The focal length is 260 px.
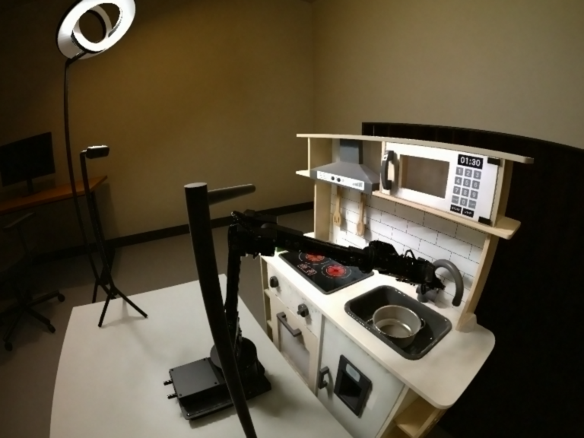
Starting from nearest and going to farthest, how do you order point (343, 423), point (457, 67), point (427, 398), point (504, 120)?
point (427, 398) → point (343, 423) → point (504, 120) → point (457, 67)

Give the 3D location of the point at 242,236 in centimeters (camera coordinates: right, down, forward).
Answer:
(-6.6, 2.3, 34.1)

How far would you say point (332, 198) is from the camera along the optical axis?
0.922 metres

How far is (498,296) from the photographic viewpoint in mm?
981

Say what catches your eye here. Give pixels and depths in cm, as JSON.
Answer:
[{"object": "microwave door", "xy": [454, 190], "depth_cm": 42.6}, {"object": "tap spout", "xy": [457, 274], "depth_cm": 47.3}]

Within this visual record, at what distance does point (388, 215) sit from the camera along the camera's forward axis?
2.312 feet

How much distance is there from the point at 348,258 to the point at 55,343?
1.671 m

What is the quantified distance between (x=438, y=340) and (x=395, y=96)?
2.007 meters

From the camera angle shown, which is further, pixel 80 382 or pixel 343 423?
pixel 343 423

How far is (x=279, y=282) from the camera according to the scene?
81.2 centimetres

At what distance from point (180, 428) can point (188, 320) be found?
36.6cm

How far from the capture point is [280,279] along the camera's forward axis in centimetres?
80.2

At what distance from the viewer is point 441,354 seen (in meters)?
0.414

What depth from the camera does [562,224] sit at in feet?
2.187

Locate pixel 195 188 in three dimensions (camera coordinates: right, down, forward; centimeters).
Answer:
(-5.5, -1.7, 13.7)

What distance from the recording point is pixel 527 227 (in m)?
0.820

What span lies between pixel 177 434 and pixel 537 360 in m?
1.553

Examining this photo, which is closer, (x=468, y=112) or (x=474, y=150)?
(x=474, y=150)
